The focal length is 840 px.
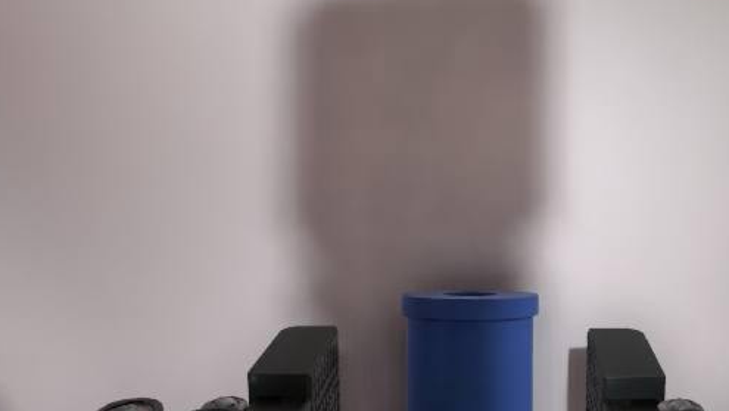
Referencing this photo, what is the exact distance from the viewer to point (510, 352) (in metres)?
0.12

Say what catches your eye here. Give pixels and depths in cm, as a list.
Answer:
- thread spool (452,335): 12.4 cm

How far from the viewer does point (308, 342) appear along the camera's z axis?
117mm

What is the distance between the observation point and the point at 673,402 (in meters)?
0.09

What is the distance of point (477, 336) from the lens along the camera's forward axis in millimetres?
124

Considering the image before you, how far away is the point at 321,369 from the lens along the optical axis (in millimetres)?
113
